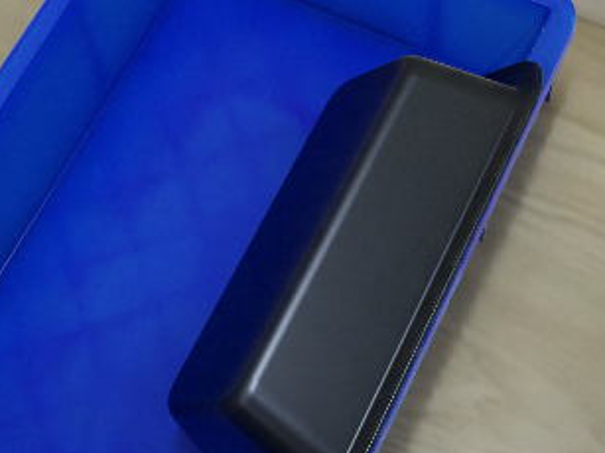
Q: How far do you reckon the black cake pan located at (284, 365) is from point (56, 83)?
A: approximately 227 millimeters
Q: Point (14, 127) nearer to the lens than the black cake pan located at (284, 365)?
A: no
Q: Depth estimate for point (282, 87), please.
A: approximately 808 millimeters
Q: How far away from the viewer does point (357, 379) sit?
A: approximately 623 millimeters
